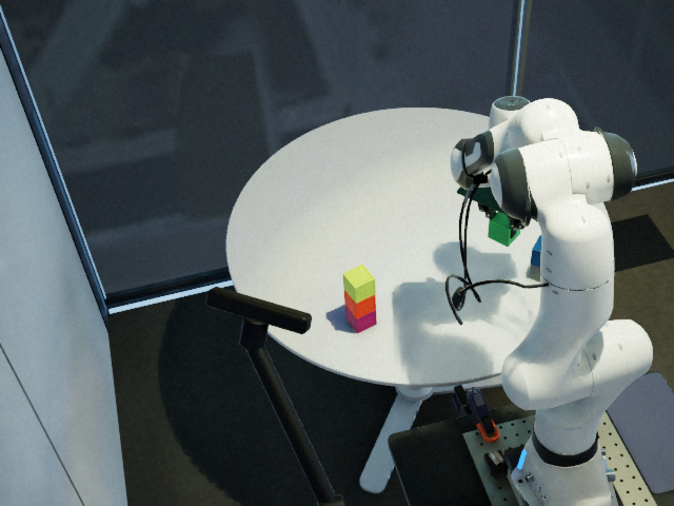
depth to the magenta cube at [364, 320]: 7 feet
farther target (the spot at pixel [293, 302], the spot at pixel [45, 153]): the spot at pixel [45, 153]
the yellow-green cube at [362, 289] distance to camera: 7 feet
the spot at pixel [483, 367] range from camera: 7 feet
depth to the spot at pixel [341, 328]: 7 feet
